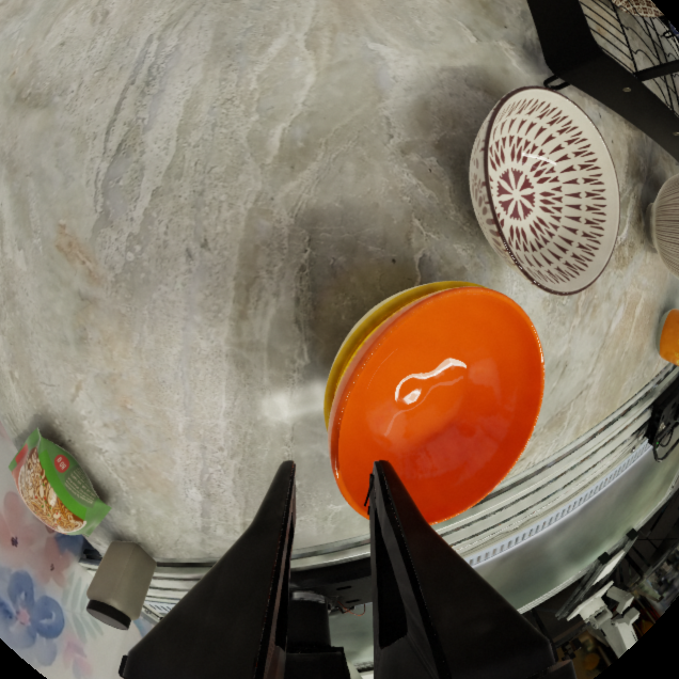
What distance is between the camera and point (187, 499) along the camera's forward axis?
21.9cm

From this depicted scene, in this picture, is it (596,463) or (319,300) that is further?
(596,463)

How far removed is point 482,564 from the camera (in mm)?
310

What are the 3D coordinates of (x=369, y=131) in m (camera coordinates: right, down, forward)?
(0.020, -0.120, 0.154)

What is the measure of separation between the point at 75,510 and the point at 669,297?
0.657 metres

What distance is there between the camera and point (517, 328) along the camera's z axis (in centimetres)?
13.6

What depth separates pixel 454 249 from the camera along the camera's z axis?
182 mm

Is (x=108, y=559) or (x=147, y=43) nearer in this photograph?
(x=147, y=43)

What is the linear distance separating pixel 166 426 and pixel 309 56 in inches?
10.45

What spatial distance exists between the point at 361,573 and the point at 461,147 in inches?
14.37

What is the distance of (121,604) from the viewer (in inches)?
6.52

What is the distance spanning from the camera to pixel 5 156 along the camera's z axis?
0.368ft

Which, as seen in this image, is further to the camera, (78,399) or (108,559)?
(108,559)

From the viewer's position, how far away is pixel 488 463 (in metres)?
0.153

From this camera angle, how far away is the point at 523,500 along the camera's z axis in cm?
27.7

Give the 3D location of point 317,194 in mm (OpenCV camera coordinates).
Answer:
(-12, -81, 163)

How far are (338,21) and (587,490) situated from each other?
56.4 centimetres
